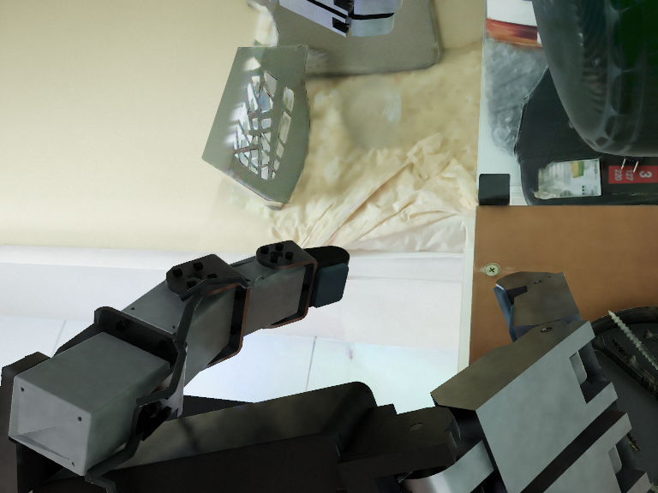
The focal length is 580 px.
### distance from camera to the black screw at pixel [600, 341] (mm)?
300

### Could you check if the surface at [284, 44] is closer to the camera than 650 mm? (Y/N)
N

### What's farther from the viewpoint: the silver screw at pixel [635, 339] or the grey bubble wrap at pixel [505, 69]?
grey bubble wrap

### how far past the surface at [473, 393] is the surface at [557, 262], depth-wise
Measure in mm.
178

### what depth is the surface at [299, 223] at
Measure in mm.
1277

